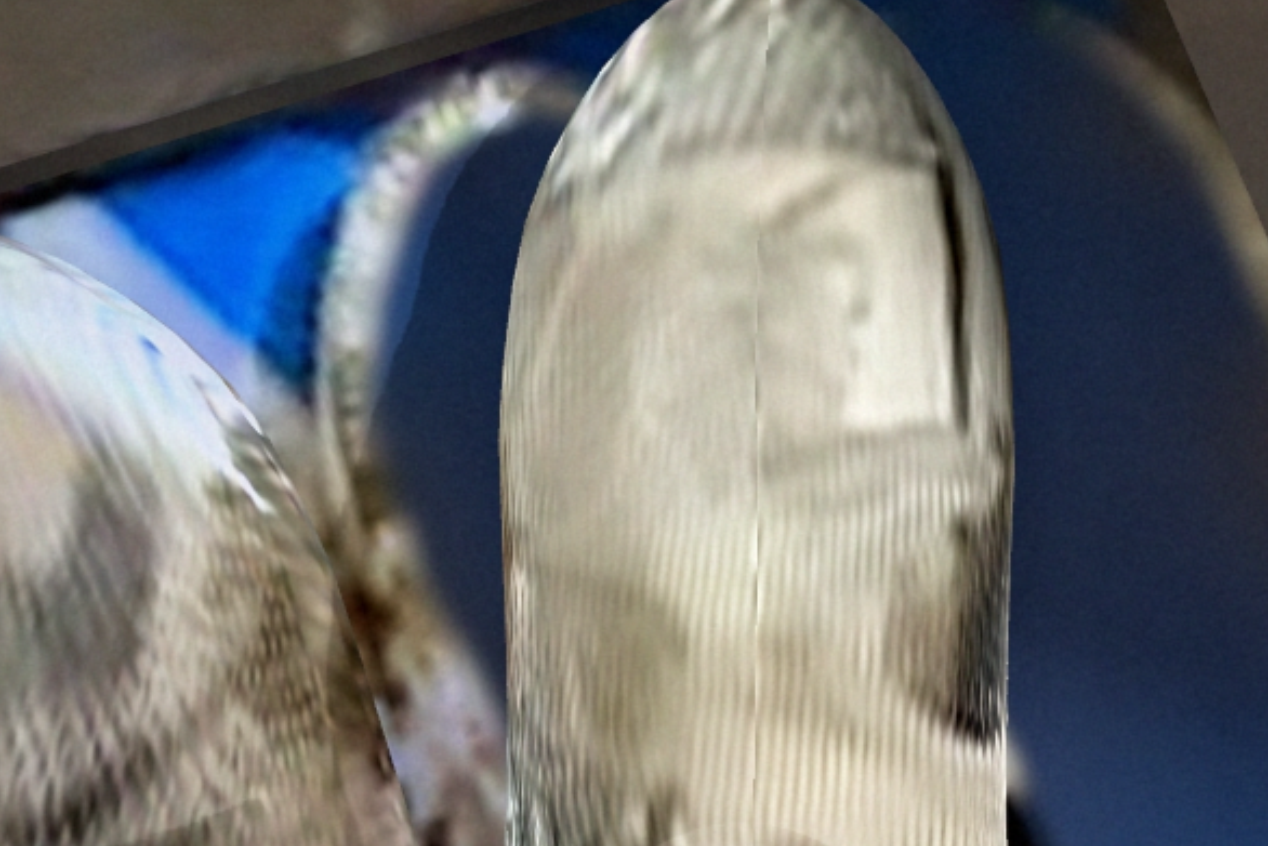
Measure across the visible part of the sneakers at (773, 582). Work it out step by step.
Real span: about 6.2 cm
Opposite edges: (504, 582), (1010, 582)
Span in the image = 1010 - 504 = 506 px
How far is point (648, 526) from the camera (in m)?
0.13
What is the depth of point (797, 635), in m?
0.12
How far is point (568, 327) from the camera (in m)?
0.15
